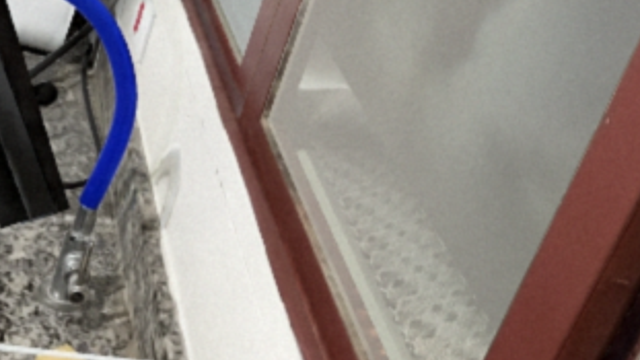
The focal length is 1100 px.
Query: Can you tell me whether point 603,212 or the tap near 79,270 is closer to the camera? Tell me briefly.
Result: Closer: point 603,212
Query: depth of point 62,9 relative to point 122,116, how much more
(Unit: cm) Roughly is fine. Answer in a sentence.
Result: Point 62,9 sits 52 cm further back.
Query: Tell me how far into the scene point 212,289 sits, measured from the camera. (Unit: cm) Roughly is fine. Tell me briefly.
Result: About 94 cm from the camera.
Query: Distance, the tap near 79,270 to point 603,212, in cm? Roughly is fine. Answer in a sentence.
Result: They're about 64 cm apart.
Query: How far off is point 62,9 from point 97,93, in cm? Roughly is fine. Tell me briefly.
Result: Estimated: 13 cm.
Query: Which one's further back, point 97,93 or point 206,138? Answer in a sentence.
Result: It would be point 97,93.
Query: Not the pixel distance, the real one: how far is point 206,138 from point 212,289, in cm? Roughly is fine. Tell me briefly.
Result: Estimated: 17 cm.
